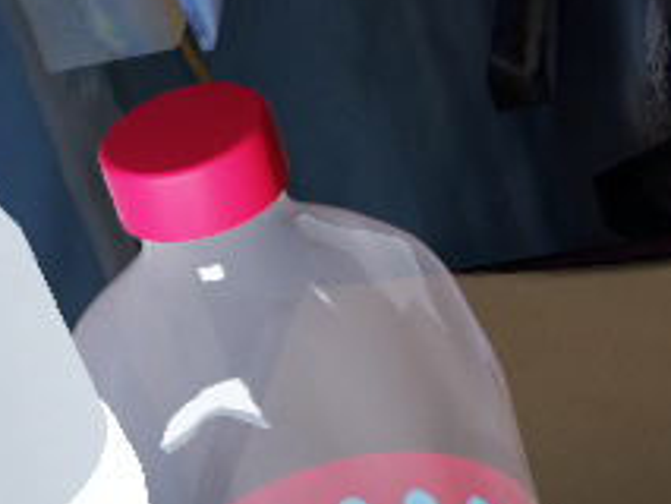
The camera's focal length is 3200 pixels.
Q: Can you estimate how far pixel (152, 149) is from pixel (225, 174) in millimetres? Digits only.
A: 15
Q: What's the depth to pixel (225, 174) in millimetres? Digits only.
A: 527
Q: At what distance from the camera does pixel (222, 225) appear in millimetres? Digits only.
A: 531
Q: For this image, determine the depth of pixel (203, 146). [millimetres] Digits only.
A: 530
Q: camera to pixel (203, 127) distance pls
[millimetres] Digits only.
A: 536
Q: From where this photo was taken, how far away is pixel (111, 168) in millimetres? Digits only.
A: 533
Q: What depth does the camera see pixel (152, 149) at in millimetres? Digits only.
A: 534
